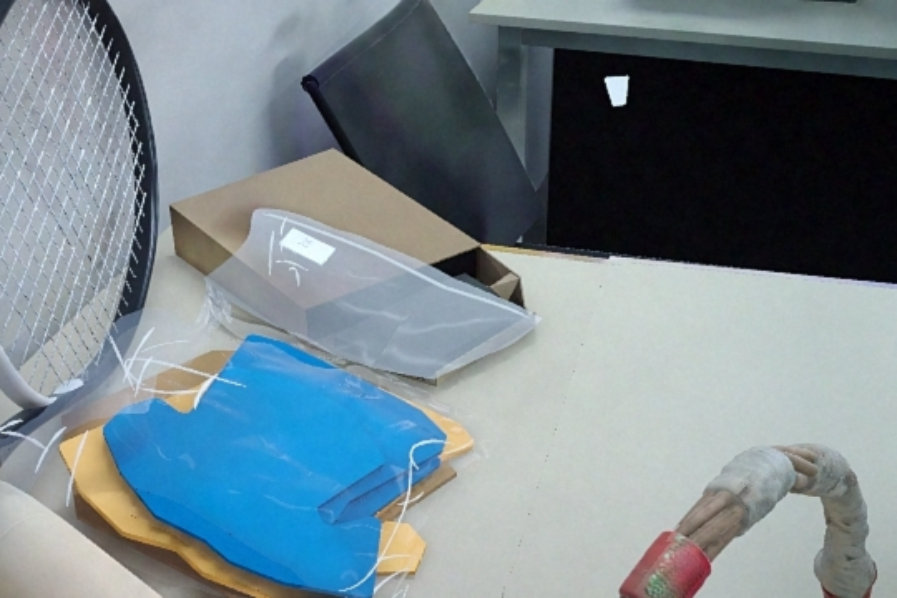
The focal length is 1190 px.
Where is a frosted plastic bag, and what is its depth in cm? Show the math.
Location: (352, 308)
Opposite edges: (241, 245), (484, 357)
Size in pixels = sqrt((484 - 241)^2 + (357 - 245)^2) = 268 px
True size ≈ 20.5 cm
Depth = focal length * true size / size in pixels = 1190 * 20.5 / 268 = 91.0 cm
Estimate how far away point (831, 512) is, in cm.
40.6
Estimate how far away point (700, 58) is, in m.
1.712
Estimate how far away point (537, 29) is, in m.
1.787
